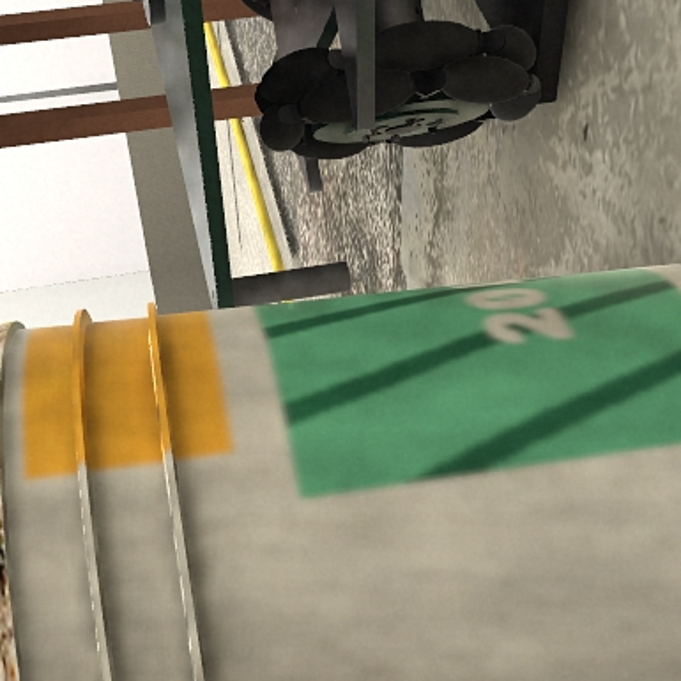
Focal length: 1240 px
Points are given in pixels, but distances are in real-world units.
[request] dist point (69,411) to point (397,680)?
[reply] 179 millimeters
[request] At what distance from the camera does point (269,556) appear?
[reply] 500 millimeters
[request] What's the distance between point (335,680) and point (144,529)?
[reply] 98 millimeters
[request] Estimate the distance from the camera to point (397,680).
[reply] 499 millimeters
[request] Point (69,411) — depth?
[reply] 534 millimeters
